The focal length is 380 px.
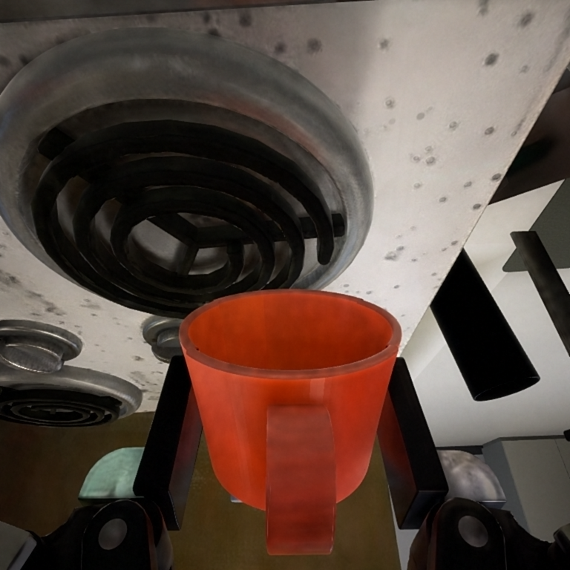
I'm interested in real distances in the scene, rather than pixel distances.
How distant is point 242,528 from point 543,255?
32.1 centimetres

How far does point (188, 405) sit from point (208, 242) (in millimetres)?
66

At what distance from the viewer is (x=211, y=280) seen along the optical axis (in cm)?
15.9

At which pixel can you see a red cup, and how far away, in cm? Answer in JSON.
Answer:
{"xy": [249, 350], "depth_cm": 12.5}

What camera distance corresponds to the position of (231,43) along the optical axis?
95 millimetres

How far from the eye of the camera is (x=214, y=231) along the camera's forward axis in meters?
0.143

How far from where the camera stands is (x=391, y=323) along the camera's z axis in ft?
0.324

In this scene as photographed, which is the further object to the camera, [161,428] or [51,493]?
[51,493]

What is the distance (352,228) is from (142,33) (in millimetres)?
86

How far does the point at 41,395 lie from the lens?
0.913 feet

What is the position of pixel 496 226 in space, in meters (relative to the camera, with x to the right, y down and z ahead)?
(0.567, -0.156, 1.030)

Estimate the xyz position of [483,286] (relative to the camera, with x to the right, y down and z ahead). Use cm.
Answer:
(37.8, 0.4, 73.0)

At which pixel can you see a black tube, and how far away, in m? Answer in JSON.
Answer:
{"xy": [490, 362], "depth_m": 0.648}

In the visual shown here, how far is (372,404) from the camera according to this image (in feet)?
0.278

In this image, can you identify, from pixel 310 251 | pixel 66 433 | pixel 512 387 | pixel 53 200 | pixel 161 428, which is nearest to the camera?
pixel 161 428

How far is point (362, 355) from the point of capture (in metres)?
0.114

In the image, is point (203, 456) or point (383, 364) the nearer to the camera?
point (383, 364)

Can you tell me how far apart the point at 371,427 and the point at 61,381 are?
25.8 cm

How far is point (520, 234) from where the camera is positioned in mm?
268
